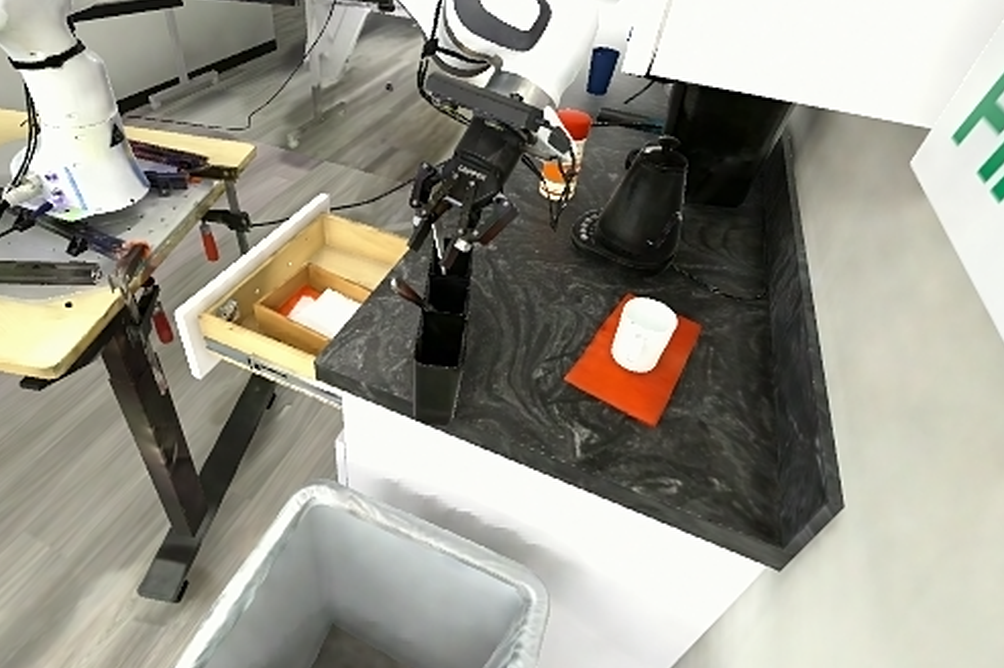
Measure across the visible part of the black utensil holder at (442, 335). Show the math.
Actual size ≈ 6.4 cm
Endpoints: (417, 331), (466, 336)
Size in the image = sqrt((466 - 417)^2 + (336 - 331)^2) = 49 px
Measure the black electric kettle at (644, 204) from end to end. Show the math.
Actual size ≈ 15.7 cm
Endpoints: (630, 260), (653, 169)
Size in the image = sqrt((653 - 630)^2 + (260 - 169)^2) = 94 px
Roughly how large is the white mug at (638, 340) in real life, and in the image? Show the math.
Actual size ≈ 10.5 cm
Endpoints: (625, 367), (658, 301)
Size in the image = sqrt((658 - 625)^2 + (367 - 301)^2) = 74 px
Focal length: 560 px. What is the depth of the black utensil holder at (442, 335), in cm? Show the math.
Depth = focal length * actual size / size in the image = 560 * 6.4 / 49 = 73.1 cm
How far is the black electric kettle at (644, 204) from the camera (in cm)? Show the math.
Depth = focal length * actual size / size in the image = 560 * 15.7 / 94 = 93.5 cm
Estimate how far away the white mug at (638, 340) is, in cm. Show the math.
Depth = focal length * actual size / size in the image = 560 * 10.5 / 74 = 79.5 cm
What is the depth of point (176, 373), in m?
1.843
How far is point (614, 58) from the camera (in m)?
1.593
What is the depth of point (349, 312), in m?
1.063
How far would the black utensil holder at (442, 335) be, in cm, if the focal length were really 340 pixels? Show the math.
Depth = focal length * actual size / size in the image = 340 * 6.4 / 49 = 44.4 cm
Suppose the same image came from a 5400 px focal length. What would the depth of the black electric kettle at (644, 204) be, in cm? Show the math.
Depth = focal length * actual size / size in the image = 5400 * 15.7 / 94 = 901.9 cm
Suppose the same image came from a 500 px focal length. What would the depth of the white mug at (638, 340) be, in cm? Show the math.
Depth = focal length * actual size / size in the image = 500 * 10.5 / 74 = 70.9 cm
